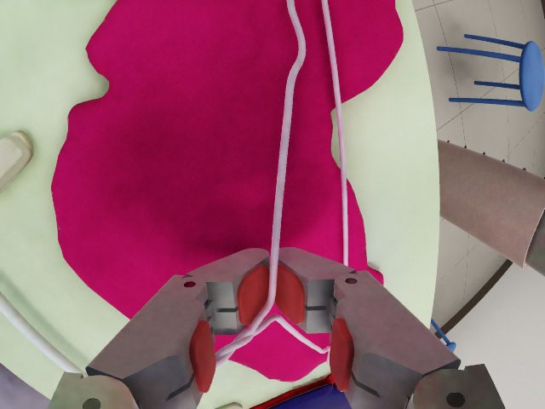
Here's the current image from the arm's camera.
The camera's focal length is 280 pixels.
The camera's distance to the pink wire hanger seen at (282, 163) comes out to 5.5 inches.
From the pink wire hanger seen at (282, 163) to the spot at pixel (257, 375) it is 12.4 inches.
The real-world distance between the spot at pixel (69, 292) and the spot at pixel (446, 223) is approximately 74.2 inches.
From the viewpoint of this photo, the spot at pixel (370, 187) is 10.3 inches away.
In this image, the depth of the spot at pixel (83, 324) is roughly 8.6 inches.
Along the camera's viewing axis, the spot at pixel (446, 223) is 61.7 inches out.
